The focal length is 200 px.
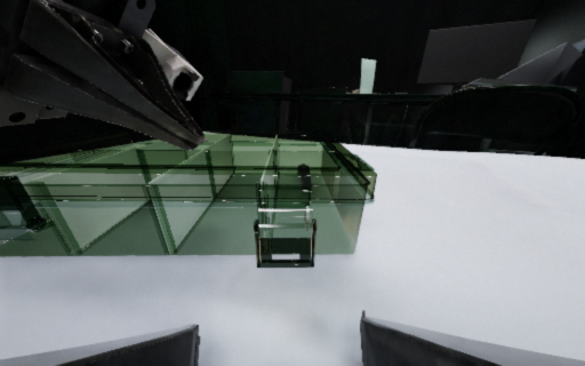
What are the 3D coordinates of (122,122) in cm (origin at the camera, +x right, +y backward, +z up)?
(-9.2, -10.7, 3.2)

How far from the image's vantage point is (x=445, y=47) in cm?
131.3

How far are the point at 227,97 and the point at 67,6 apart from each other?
50.95 inches

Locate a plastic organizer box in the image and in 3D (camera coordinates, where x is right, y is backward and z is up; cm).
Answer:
(215,211), at (-3.5, -8.9, -1.3)

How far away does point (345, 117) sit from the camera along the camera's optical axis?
73.41 inches

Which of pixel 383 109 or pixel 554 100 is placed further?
pixel 383 109

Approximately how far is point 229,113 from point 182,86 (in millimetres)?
1521

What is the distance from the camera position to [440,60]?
1.342 m

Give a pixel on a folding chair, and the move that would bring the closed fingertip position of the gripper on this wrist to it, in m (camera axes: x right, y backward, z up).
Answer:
(520, 124), offset (0.770, -0.609, 0.245)

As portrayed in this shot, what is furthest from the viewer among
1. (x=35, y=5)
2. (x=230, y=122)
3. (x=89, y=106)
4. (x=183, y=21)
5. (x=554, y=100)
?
(x=230, y=122)

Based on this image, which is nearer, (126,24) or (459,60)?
(126,24)

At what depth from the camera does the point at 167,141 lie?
0.388ft

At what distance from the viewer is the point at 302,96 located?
1.082m

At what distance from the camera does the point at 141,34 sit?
0.133m

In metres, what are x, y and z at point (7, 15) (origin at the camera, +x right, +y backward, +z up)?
(-0.112, -0.078, 0.066)

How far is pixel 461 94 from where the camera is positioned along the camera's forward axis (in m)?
0.658

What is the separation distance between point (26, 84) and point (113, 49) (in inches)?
1.74

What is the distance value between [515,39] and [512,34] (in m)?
0.035

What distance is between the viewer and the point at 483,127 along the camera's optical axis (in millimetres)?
718
